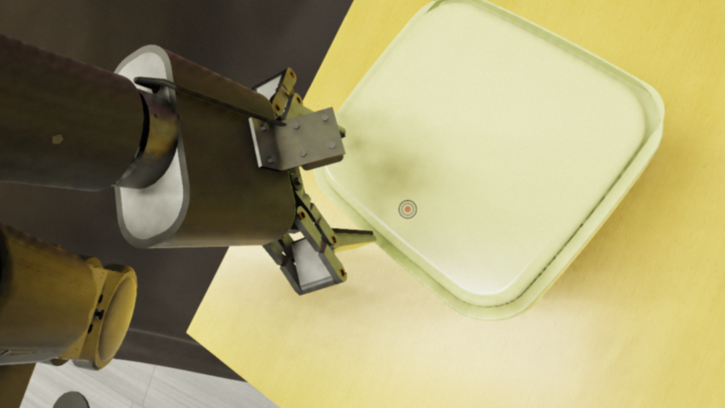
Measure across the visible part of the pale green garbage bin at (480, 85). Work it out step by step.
Physical size ≈ 22.0 cm
Edges: (395, 260), (570, 41)
Size in the image = √((570 − 395)² + (260 − 41)²) = 280 px
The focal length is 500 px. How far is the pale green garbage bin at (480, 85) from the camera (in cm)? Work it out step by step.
Depth = focal length × physical size ÷ size in the image = 500 × 22.0 ÷ 280 = 39.3 cm
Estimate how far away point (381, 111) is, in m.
0.42
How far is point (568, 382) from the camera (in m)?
0.56
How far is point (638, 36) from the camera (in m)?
0.64
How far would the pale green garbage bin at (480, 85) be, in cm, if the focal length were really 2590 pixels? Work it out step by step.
Depth = focal length × physical size ÷ size in the image = 2590 × 22.0 ÷ 280 = 203.5 cm
